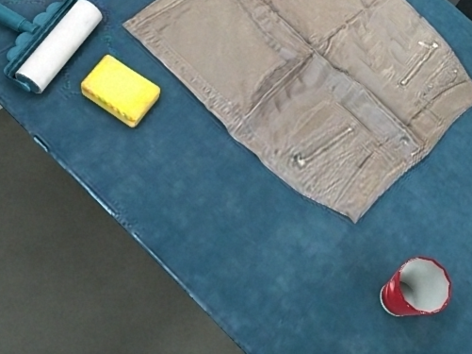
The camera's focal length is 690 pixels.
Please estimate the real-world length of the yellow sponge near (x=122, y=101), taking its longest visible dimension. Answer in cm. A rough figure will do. 10 cm
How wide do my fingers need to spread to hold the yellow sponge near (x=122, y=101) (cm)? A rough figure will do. 7 cm
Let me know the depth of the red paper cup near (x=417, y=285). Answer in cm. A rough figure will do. 102 cm
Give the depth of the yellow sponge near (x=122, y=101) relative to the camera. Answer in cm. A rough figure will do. 104 cm
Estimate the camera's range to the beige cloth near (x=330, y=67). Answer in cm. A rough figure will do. 116 cm
